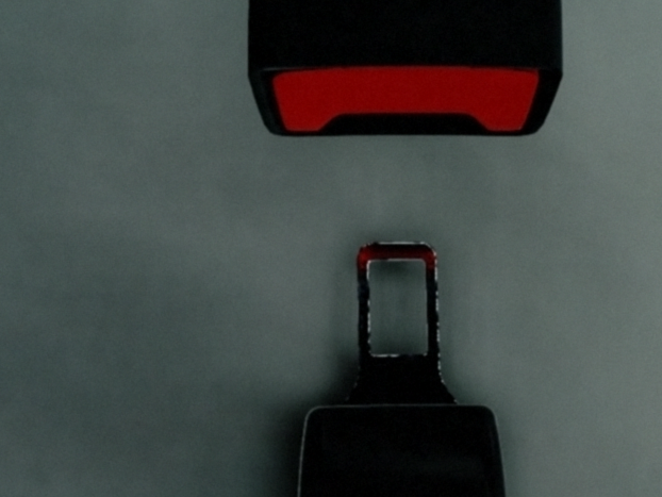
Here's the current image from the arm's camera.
**Question:** how far away is point (118,93) from the camera in this shot
(in mm) Number only.
**Answer:** 210

**Question:** What's the camera's distance to point (21,456)? (in mm) Number only.
**Answer:** 191

**Question:** Estimate how far from the lens point (31,211) is. (in mm) Number only.
**Answer:** 205

**Question:** Quick check: how far is point (118,93) from point (31,211)? (in mm) Number only.
**Answer:** 41

**Question:** distance camera point (209,192)
(in mm) Number only.
**Answer:** 202

**Question:** how far away is point (634,374) from the camera in this shot
(in mm) Number only.
**Answer:** 184

**Question:** What depth would a depth sensor at the camera report for point (63,224)? (in mm) Number only.
**Answer:** 203

**Question:** What depth does the camera see point (62,222) at? (in mm) Number only.
**Answer:** 203

